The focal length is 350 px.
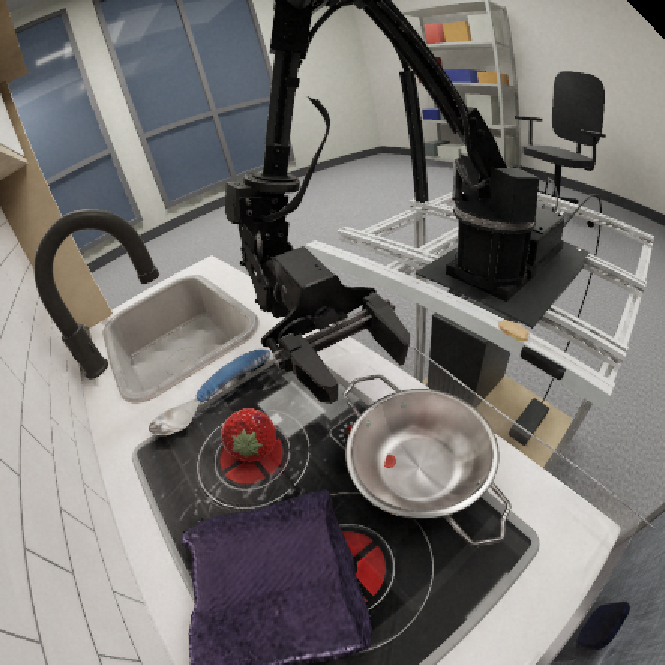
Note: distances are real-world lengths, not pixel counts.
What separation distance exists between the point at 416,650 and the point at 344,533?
0.089 meters

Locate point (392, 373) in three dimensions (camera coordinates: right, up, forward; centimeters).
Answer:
(5.4, -3.5, 30.5)

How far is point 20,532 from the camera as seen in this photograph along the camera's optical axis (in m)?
0.093

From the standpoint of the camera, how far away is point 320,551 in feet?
0.566

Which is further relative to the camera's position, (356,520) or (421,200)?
(421,200)

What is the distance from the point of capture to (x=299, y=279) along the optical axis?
0.247m

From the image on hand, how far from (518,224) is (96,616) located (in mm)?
446

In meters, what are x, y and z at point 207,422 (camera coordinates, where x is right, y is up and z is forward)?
(-0.107, -0.077, 0.279)

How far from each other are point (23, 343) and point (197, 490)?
0.689ft

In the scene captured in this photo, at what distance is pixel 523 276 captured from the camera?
35.6 centimetres

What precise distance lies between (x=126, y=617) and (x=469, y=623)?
0.199m

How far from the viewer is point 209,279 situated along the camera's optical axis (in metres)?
0.508

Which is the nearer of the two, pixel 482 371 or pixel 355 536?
pixel 355 536

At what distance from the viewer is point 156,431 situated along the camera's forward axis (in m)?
0.265

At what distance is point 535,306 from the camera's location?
34.4 cm

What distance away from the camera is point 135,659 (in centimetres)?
10.0

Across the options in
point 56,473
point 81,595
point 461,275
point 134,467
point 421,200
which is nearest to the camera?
point 81,595

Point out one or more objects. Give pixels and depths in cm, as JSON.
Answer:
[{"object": "blue handled spoon", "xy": [257, 358], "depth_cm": 32.4}, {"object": "strawberry", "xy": [254, 439], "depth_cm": 22.5}, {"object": "silver metal bowl", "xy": [439, 434], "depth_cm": 23.8}, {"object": "purple cloth", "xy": [278, 614], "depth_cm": 14.3}]
